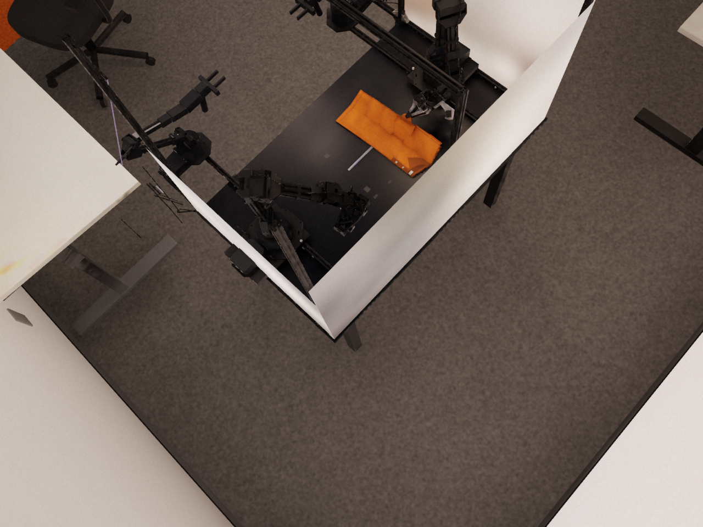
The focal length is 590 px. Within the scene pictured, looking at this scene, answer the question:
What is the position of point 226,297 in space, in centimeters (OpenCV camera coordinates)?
(-63.5, 17.4, 298.5)

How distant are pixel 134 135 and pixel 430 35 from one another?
126.6 centimetres

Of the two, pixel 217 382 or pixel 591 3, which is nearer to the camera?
pixel 591 3

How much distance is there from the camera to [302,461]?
8.888 feet

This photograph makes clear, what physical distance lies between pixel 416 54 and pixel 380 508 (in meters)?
1.982

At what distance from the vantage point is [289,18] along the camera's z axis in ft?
11.481

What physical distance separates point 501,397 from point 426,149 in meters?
1.217

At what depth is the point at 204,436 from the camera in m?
2.779

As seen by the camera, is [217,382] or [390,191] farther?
[217,382]

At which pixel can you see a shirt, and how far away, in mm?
(403, 144), 2330 mm

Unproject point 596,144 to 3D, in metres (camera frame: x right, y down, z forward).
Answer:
(1.282, -0.623, 3.093)

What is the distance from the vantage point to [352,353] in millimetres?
2848

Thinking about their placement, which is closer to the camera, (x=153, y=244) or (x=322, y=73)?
(x=153, y=244)

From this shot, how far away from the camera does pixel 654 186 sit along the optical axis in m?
2.996

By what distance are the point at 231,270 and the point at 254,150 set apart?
69.5 cm

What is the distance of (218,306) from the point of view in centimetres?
297.4

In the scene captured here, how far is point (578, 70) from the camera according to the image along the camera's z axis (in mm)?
3240

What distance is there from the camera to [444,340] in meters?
2.833
